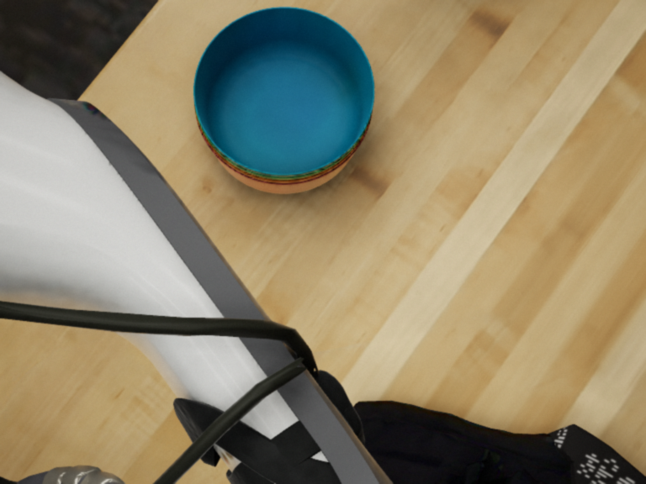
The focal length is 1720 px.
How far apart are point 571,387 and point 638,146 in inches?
6.95

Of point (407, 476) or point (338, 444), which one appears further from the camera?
point (407, 476)

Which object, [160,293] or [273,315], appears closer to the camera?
[160,293]

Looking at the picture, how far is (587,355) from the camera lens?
1.137 m

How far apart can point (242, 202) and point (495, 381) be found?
0.207m

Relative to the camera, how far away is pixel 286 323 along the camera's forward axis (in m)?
1.139

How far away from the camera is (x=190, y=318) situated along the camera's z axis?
1.651 feet

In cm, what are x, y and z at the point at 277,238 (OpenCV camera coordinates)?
(-3.1, -0.3, 115.6)

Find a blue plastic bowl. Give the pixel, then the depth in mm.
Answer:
[249, 105], 1160 mm

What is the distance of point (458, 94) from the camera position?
3.897 ft

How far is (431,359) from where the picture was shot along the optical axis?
1134mm

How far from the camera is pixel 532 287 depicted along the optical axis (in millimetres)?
1149

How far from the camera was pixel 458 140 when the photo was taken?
1178 millimetres

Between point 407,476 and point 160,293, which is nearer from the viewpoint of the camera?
point 160,293

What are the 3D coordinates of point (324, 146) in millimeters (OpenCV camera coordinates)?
(1, -64, 1152)

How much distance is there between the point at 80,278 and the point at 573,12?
0.743m

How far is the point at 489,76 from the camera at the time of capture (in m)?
1.192

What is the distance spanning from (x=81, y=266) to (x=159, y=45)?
0.684m
